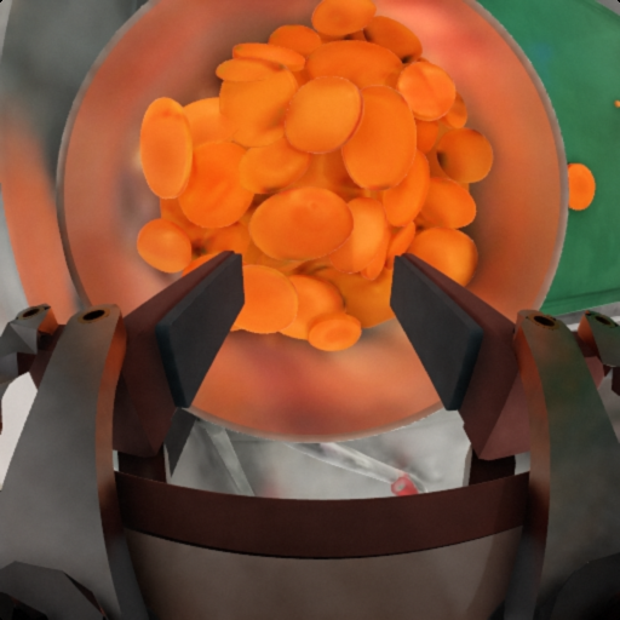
Calculate the distance from the spot at [417, 225] to the carrot slice at [305, 229]. (Unit: millimeters)
approx. 71mm
Give me the range from the camera to the spot at [124, 218]. (Unit: millimeters)
approx. 138mm
For this image, determine the depth of the carrot slice at [305, 229]. (Unit: millimeters)
approx. 125mm
